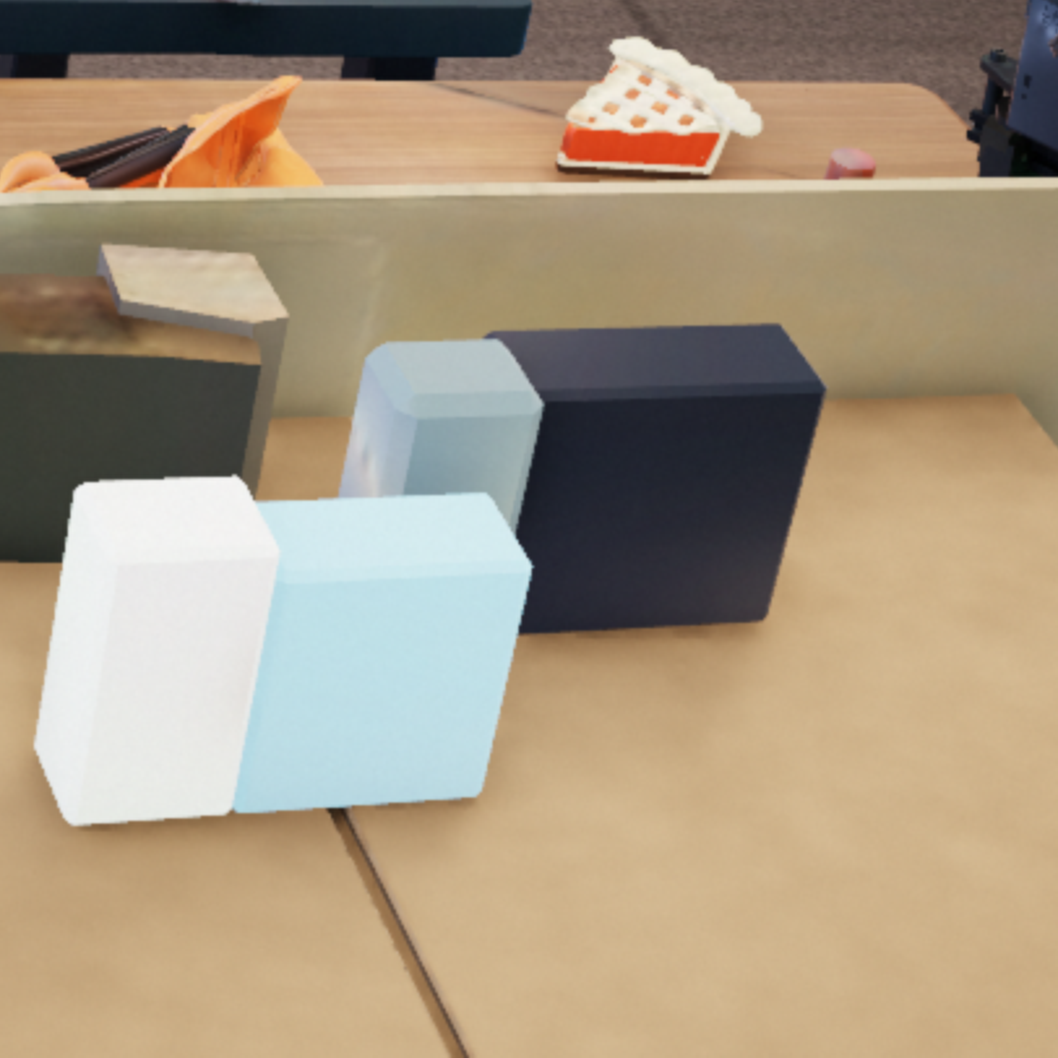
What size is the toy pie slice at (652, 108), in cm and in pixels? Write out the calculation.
True size ≈ 6.2 cm
Edge pixels: (576, 104), (758, 114)
Size in pixels = √((758 − 576)² + (114 − 104)²) = 182 px
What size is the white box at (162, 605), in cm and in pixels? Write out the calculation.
True size ≈ 7.7 cm
Edge pixels: (129, 820), (183, 479)
Size in pixels = √((183 − 129)² + (820 − 479)²) = 345 px
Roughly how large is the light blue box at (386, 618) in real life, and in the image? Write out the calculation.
True size ≈ 7.0 cm
Edge pixels: (372, 804), (396, 498)
Size in pixels = √((396 − 372)² + (804 − 498)²) = 307 px
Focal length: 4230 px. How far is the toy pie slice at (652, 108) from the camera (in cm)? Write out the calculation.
Depth = focal length × true size ÷ size in pixels = 4230 × 6.2 ÷ 182 = 144.1 cm
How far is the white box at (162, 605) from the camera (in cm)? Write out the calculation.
Depth = focal length × true size ÷ size in pixels = 4230 × 7.7 ÷ 345 = 94.4 cm
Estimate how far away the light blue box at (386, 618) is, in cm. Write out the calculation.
Depth = focal length × true size ÷ size in pixels = 4230 × 7.0 ÷ 307 = 96.4 cm
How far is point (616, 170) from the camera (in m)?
1.431
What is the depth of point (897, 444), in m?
1.124
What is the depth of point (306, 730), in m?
0.926
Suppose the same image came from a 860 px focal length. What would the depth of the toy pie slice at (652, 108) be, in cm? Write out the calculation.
Depth = focal length × true size ÷ size in pixels = 860 × 6.2 ÷ 182 = 29.3 cm
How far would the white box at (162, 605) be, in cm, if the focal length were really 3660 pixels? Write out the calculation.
Depth = focal length × true size ÷ size in pixels = 3660 × 7.7 ÷ 345 = 81.7 cm
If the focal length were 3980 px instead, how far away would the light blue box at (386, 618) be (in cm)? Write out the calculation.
Depth = focal length × true size ÷ size in pixels = 3980 × 7.0 ÷ 307 = 90.7 cm
